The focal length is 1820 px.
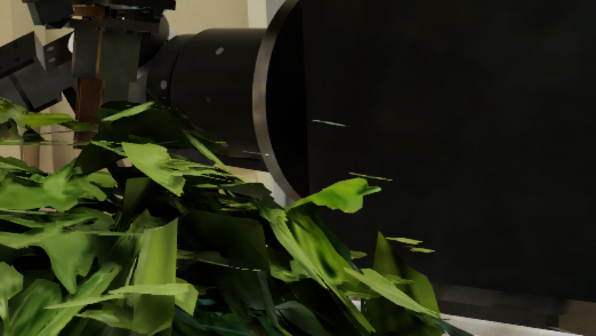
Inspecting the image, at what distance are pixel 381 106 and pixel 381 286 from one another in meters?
0.563

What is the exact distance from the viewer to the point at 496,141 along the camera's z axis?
139.8 cm

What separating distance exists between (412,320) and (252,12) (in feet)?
3.593

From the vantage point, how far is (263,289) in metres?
0.833

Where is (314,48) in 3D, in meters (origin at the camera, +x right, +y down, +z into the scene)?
(0.014, -0.098, 1.507)

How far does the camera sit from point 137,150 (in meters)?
0.842

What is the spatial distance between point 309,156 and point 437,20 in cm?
17.8

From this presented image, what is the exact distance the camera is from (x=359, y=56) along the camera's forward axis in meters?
1.476

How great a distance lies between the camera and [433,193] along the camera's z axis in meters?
1.444

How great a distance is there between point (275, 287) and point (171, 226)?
0.138 m

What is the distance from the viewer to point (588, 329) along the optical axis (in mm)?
1440

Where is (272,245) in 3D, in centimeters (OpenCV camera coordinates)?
(-1.4, 4.2, 100.2)

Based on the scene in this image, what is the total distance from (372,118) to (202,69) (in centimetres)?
22.2

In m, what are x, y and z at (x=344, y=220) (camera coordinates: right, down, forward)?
(0.038, 0.043, 1.509)

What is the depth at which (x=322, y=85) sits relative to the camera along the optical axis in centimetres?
150.6

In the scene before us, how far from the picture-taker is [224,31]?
166.4 cm

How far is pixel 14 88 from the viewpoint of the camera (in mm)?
1706

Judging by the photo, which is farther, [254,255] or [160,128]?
[160,128]

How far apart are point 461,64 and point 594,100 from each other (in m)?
0.120
